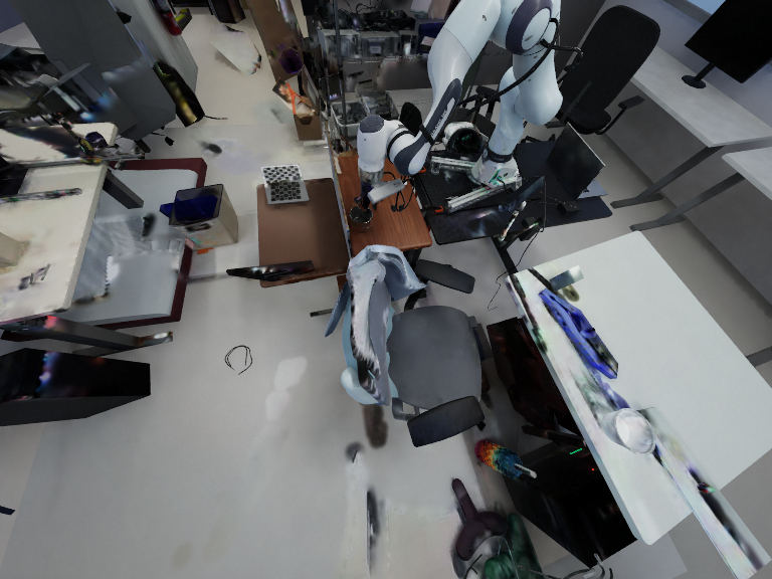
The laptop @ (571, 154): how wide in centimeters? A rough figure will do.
About 22 cm, judging by the image.
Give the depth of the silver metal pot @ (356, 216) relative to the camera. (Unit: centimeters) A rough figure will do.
Close to 102 cm.
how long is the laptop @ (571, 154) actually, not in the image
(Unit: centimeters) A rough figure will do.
Maybe 39 cm.
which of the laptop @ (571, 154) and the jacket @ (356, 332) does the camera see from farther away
The more distant is the laptop.
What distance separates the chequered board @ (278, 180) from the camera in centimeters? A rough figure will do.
The chequered board @ (278, 180) sits about 119 cm away.
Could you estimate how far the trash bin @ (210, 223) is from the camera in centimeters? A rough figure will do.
I'd say 159 cm.
